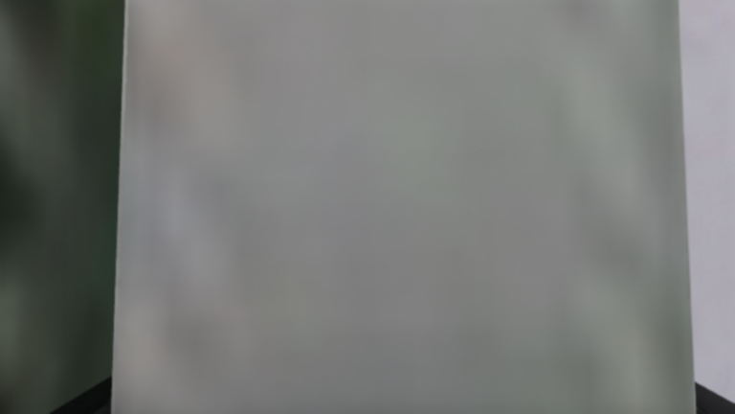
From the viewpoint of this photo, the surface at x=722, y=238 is 20.6 cm away.
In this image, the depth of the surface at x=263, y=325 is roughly 6.2 cm.
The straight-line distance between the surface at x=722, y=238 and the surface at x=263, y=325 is 21.9 cm.
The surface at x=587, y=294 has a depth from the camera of 6.2 cm.
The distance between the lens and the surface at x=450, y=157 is 6.3 cm.
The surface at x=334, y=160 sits 6.4 cm from the camera.
